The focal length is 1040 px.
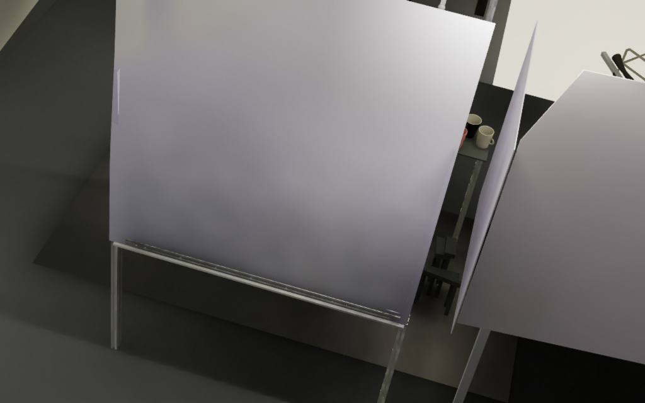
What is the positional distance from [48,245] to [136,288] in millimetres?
523

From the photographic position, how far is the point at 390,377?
14.535 ft

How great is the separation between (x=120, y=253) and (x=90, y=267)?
792 mm

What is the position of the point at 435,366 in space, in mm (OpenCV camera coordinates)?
(542, 793, 4978)

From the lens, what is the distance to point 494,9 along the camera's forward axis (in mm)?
4373

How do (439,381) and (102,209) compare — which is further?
(102,209)

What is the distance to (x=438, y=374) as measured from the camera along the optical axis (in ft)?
16.221

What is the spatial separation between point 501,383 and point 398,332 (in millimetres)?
964

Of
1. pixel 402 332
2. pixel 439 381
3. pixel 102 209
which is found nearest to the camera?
pixel 402 332

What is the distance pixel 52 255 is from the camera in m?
5.160

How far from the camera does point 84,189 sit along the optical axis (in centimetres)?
553.3

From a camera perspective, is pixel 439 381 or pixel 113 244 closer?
pixel 113 244

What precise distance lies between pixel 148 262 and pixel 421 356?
56.47 inches

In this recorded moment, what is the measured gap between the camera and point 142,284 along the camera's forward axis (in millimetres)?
5100

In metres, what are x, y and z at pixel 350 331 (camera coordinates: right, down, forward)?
(0.137, 0.635, 5.066)

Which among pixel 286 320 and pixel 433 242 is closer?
pixel 286 320

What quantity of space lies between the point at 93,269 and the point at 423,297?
1665mm

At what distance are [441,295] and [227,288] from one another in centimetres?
109.9

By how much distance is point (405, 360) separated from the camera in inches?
196.09

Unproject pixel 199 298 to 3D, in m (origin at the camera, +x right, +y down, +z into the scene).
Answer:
(-0.604, 0.477, 5.086)

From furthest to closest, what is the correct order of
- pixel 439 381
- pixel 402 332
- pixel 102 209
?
pixel 102 209, pixel 439 381, pixel 402 332

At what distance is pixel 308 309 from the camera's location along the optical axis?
202.08 inches

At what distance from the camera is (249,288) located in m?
5.180
